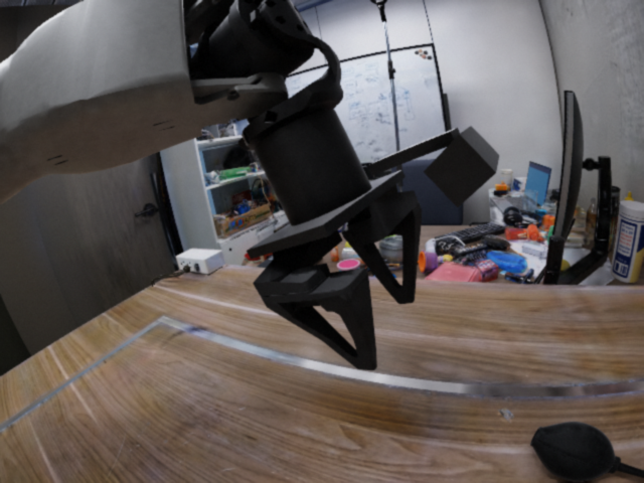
Question: Do you think the blue case located at (515, 266) or the black air blower located at (587, 453) is closer to the camera? Tell me briefly.
Answer: Going with the black air blower.

Question: I'd like to know which is nearer the camera: the headphones located at (515, 213) or the point at (571, 469). Answer in a sentence.
Answer: The point at (571, 469) is closer to the camera.

Question: Could you figure out which of the cardboard box located at (237, 221) and the point at (527, 259) is farther away? Answer in a sentence.
Answer: The cardboard box located at (237, 221) is deeper.

Question: How far is the point at (468, 304) from where the picture was taken? Answer in a sentence.
Answer: I'd say 446 mm.

Question: Tell me how far it is between the blue case located at (515, 266) and the cardboard box located at (237, 221). Tell me briefly.
Answer: About 1711 mm.

Question: Of the point at (399, 112) and the point at (332, 206), which sits deeper in the scene? Answer in a sentence.
Answer: My answer is the point at (399, 112).

